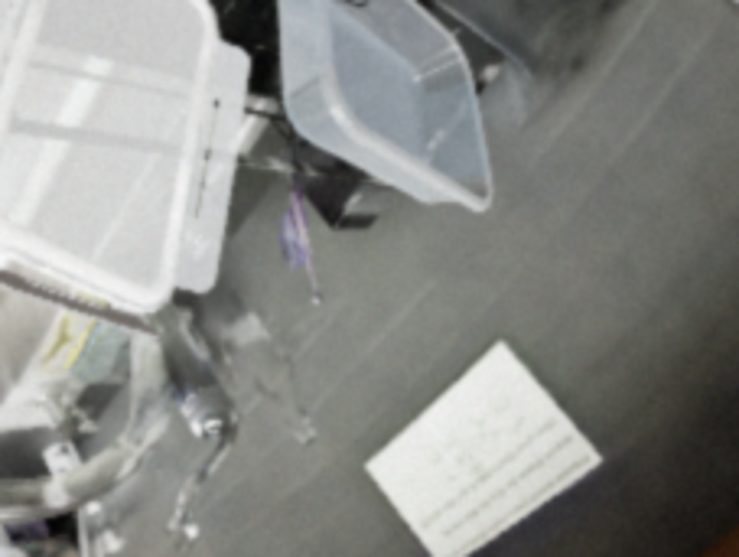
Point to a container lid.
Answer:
[135,122]

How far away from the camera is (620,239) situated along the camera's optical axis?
49.1 centimetres

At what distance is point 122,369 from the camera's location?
2.297 feet

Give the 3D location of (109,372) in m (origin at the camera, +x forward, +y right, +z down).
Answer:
(0.688, -0.273, 0.108)

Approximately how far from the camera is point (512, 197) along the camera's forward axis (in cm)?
53.3

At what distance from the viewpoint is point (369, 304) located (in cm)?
60.9

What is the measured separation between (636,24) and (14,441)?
0.791 metres

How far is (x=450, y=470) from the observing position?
573mm

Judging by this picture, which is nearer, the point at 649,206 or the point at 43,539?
the point at 649,206

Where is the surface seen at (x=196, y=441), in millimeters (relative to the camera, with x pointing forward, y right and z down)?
(734, -186, 187)

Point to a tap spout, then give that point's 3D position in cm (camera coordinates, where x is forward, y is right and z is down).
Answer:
(14, 506), at (39.3, -22.4, 16.2)

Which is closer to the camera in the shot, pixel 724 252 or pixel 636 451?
pixel 724 252

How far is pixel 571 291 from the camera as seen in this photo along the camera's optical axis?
514 millimetres

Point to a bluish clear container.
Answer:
[421,135]

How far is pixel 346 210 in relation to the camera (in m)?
0.500

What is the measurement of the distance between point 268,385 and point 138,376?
0.558ft

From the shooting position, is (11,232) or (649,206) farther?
(649,206)

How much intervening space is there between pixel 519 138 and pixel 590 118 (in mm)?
61

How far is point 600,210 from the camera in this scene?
1.630ft

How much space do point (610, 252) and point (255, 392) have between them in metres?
0.375
